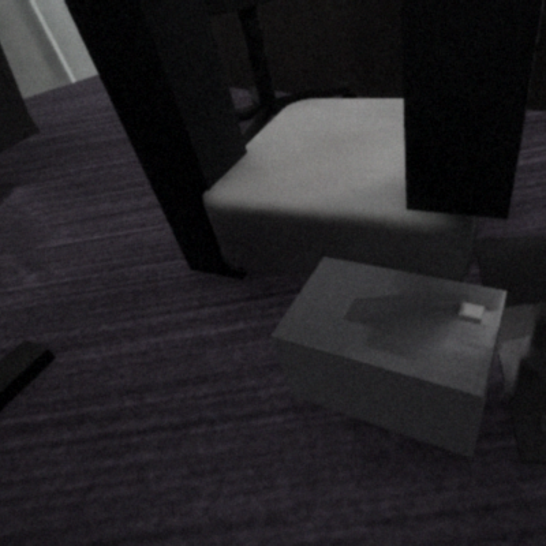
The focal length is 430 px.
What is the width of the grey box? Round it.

28 cm

